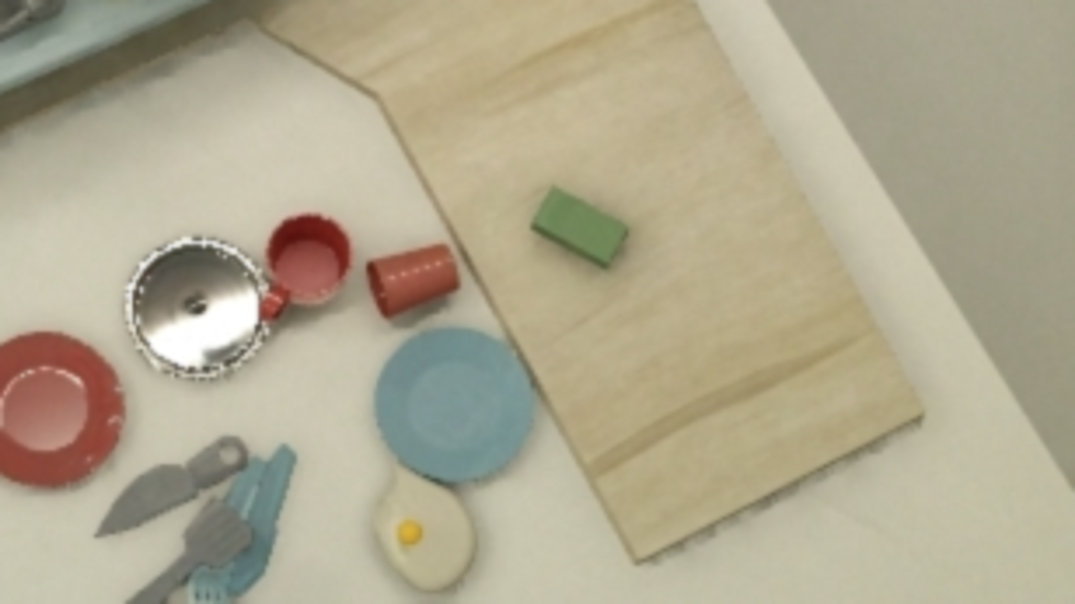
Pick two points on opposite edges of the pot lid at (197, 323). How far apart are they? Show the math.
Actual span: about 9.6 cm
Opposite edges: (197, 238), (197, 379)
Apparent span = 379 - 238 = 141 px
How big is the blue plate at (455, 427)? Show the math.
Actual span: about 10.5 cm
Opposite edges: (374, 404), (534, 404)
Apparent span = 534 - 374 = 160 px
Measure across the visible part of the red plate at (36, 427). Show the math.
Actual span: about 10.3 cm
Opposite edges: (45, 331), (45, 484)
Apparent span = 484 - 331 = 153 px
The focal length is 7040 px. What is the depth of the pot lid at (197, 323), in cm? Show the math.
Distance from the camera = focal length * actual span / apparent span = 7040 * 9.6 / 141 = 479.3 cm
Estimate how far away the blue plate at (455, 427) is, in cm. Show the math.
Distance from the camera = focal length * actual span / apparent span = 7040 * 10.5 / 160 = 462.0 cm
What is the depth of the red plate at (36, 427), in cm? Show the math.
Distance from the camera = focal length * actual span / apparent span = 7040 * 10.3 / 153 = 473.9 cm
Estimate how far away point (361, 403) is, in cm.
462.9
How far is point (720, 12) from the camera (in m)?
4.721
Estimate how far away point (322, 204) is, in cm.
467.3
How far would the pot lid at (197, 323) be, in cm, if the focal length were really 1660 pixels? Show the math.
Distance from the camera = focal length * actual span / apparent span = 1660 * 9.6 / 141 = 113.0 cm
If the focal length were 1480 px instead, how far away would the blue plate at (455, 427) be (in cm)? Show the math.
Distance from the camera = focal length * actual span / apparent span = 1480 * 10.5 / 160 = 97.1 cm
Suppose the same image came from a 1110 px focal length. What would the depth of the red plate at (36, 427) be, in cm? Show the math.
Distance from the camera = focal length * actual span / apparent span = 1110 * 10.3 / 153 = 74.7 cm
